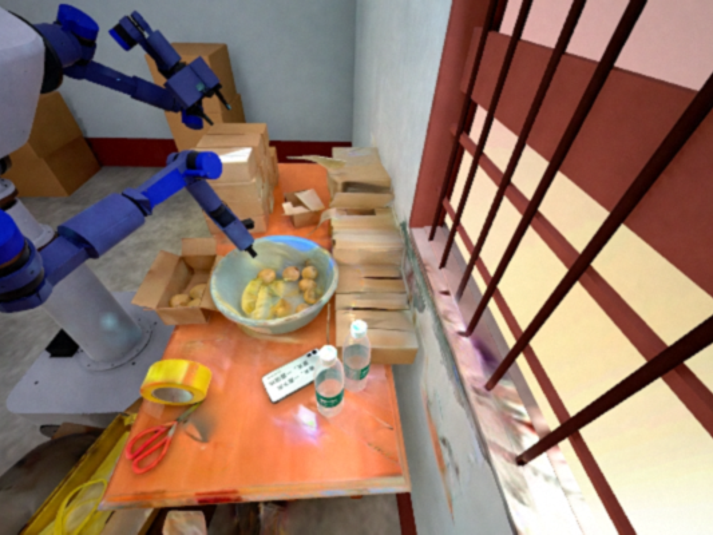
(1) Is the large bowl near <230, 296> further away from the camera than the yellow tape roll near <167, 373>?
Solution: Yes.
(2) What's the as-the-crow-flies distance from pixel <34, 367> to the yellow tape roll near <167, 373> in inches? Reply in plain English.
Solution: 38.7 in
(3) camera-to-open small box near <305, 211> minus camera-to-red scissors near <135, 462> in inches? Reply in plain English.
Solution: Roughly 21.7 in farther from the camera.
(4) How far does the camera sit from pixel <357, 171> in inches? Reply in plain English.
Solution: It's roughly 41.9 in from the lens.
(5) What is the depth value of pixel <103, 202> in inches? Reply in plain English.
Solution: I'd say 18.3 in.
